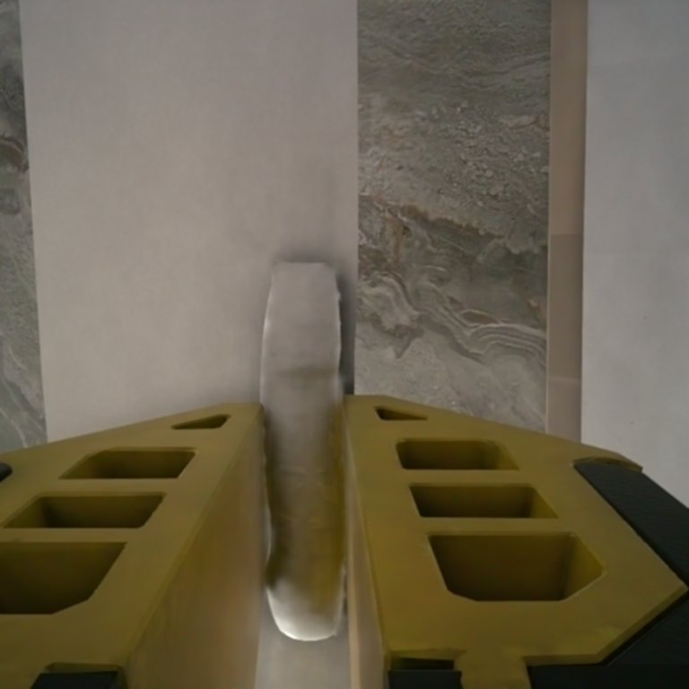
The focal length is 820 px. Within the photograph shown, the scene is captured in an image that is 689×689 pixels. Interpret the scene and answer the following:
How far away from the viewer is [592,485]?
68mm

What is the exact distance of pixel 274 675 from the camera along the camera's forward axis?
0.11 meters

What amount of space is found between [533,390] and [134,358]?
0.26 m

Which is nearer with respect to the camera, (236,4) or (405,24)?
(236,4)

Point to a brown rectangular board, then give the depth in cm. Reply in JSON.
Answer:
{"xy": [562, 294], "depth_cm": 34.1}

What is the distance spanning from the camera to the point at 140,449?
8.0cm

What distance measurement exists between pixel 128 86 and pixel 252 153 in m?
0.02

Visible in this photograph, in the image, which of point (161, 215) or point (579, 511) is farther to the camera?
point (161, 215)

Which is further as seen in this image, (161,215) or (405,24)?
(405,24)

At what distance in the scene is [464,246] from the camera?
0.36 metres

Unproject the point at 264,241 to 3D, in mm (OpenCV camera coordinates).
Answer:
(-10, -13, 104)

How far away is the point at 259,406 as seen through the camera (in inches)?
3.78

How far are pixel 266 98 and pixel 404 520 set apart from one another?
0.211ft

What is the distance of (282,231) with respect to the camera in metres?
0.10

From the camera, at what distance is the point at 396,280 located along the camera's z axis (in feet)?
1.23

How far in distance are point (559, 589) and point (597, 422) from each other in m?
0.29

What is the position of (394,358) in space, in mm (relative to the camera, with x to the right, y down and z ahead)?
(23, 6, 379)

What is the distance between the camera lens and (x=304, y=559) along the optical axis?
95 mm
